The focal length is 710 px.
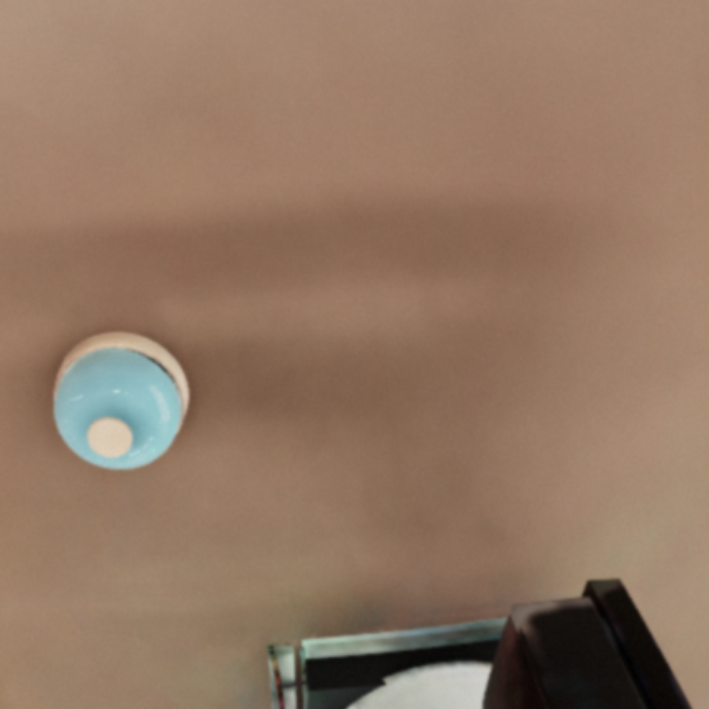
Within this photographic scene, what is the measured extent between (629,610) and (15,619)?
0.422 meters

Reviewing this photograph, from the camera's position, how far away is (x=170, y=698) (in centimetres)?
44.0

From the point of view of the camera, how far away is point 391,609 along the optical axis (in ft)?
1.388

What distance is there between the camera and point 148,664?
421 mm

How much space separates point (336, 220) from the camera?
1.012 ft

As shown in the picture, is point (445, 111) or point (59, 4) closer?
point (59, 4)

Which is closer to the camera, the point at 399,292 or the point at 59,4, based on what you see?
the point at 59,4

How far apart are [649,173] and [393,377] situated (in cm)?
16.2

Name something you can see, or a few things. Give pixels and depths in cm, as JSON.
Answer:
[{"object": "blue bell", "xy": [101, 377], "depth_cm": 29.3}]

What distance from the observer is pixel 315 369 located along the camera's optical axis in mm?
340

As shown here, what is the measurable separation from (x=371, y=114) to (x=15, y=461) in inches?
9.75

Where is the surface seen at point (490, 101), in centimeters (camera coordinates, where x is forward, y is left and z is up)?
(29.4, -6.1, 11.0)

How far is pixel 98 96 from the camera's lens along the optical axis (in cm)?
26.8

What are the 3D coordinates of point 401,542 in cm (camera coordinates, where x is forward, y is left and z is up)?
(39.7, -2.8, -10.7)

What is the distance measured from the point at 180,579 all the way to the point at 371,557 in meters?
0.112

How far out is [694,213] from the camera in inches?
13.02

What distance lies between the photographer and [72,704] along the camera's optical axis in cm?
43.6
